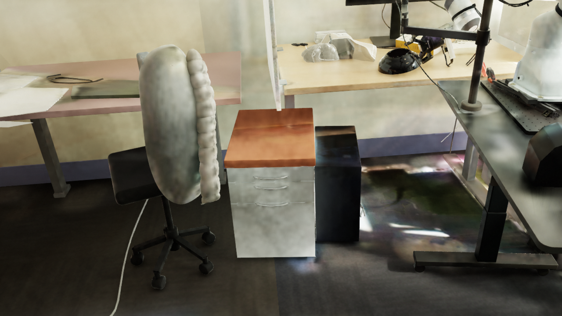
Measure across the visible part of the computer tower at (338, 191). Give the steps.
Real span ≈ 60.7 cm
Endpoints: (338, 126), (338, 241)
Span in the image = 241 - 126 = 115 px
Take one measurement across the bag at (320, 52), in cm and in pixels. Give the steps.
Real span ≈ 16.1 cm
Endpoints: (303, 60), (334, 47)
Span in the image = sqrt((334 - 303)^2 + (60 - 47)^2) = 34 px
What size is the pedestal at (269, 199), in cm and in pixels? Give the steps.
Real span ≈ 75.6 cm
Endpoints: (268, 108), (271, 257)
Span in the image = sqrt((271 - 268)^2 + (257 - 108)^2) = 149 px
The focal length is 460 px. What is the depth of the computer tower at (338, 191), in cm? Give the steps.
Distance from the camera = focal length * real span / span in the image = 460 * 60.7 / 115 = 242.8 cm
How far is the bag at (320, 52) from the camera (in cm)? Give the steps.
Distance from the camera = focal length * real span / span in the image = 460 * 16.1 / 34 = 217.8 cm
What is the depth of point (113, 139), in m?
2.905
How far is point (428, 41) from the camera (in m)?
2.093
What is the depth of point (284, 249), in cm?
219.9
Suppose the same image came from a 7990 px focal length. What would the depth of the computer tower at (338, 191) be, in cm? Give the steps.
Distance from the camera = focal length * real span / span in the image = 7990 * 60.7 / 115 = 4217.3 cm
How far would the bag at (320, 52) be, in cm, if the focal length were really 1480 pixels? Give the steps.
Distance from the camera = focal length * real span / span in the image = 1480 * 16.1 / 34 = 700.8 cm
